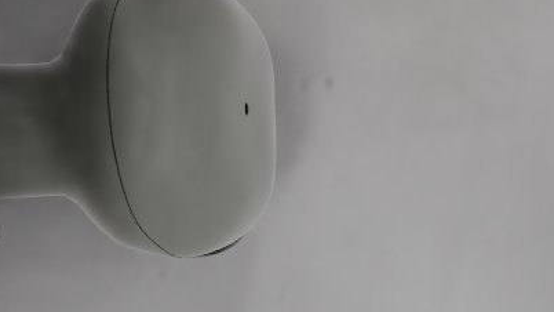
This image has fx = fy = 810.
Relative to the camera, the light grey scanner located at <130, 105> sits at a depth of 147 mm.
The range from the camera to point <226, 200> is 172 mm.
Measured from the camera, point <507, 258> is 296 mm away.
